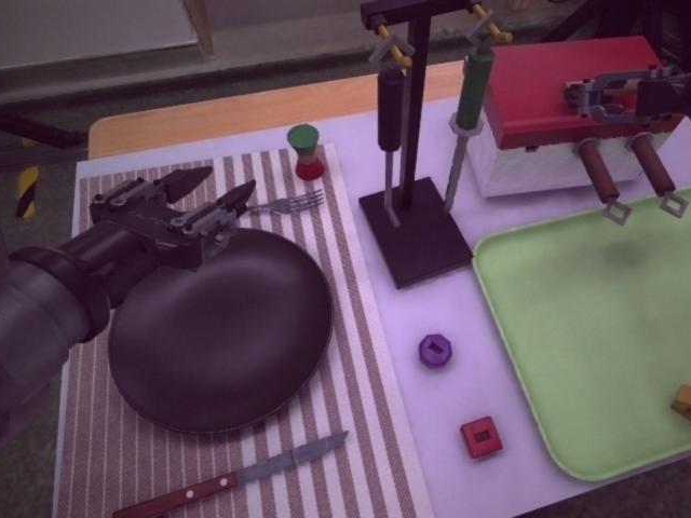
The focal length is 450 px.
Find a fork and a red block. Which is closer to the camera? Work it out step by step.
Fork: at (278, 204), depth ≈ 52.9 cm
Red block: at (489, 426), depth ≈ 41.2 cm
Compare the depths: 41.2 < 52.9
Answer: red block
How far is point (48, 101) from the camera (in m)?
1.411
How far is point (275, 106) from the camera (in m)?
0.639
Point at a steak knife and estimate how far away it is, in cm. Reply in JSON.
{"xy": [167, 501], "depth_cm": 37.5}
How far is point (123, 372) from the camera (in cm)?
41.4
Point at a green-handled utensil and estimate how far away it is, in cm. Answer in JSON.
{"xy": [466, 124], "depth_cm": 37.4}
